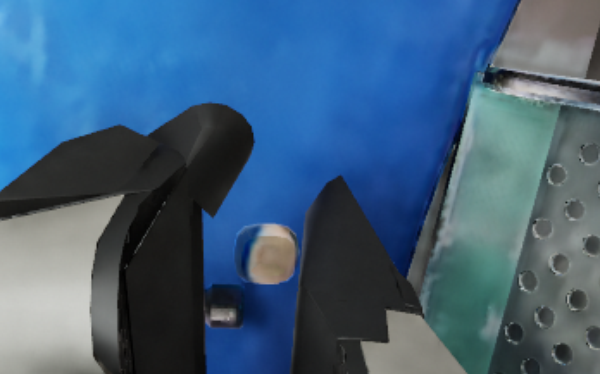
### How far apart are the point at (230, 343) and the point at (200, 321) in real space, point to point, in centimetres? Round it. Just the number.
6

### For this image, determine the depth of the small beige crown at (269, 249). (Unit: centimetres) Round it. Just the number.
13

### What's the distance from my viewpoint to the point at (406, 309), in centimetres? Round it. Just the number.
11

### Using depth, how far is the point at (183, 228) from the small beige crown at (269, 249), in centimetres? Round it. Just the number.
3

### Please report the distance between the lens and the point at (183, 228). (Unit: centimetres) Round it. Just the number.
10

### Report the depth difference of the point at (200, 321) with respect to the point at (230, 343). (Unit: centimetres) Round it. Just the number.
-5

